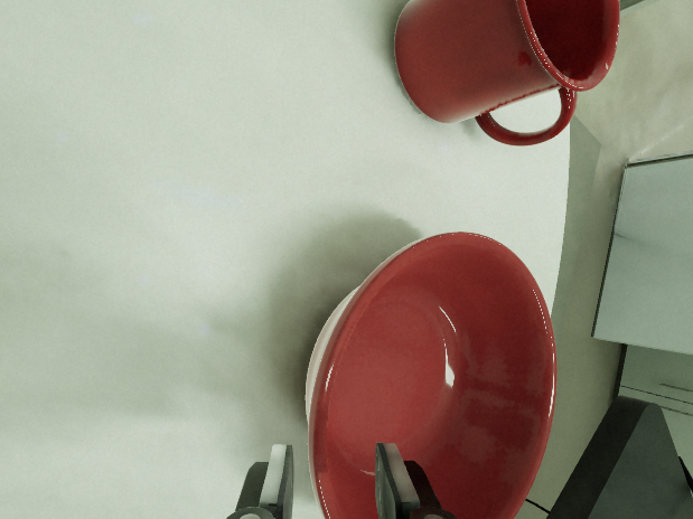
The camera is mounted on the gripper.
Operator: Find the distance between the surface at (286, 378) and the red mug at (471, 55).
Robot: approximately 18.8 centimetres
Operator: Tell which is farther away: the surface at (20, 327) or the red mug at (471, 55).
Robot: the red mug at (471, 55)
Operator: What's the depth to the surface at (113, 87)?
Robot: approximately 15.1 centimetres
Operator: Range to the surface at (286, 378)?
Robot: approximately 19.9 centimetres
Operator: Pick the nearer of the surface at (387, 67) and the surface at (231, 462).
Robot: the surface at (231, 462)
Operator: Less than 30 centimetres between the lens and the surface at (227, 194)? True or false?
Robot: true
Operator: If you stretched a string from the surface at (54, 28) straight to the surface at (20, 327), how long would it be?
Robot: approximately 11.3 centimetres
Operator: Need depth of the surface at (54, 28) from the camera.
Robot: approximately 14.0 centimetres
